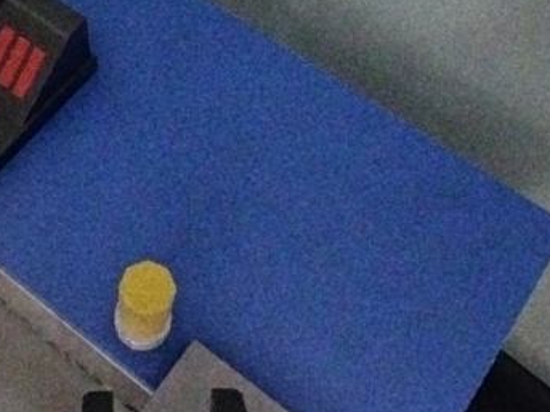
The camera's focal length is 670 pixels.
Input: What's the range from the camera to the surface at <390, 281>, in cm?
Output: About 26.6 cm from the camera.
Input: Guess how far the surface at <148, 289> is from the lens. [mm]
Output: That's 197 mm.
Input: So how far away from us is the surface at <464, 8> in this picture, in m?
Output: 0.292 m from the camera.
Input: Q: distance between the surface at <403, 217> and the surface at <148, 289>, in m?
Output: About 0.119 m apart.
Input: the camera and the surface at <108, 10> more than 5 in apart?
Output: yes
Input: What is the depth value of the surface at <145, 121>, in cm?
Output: Somewhere near 27.1 cm.
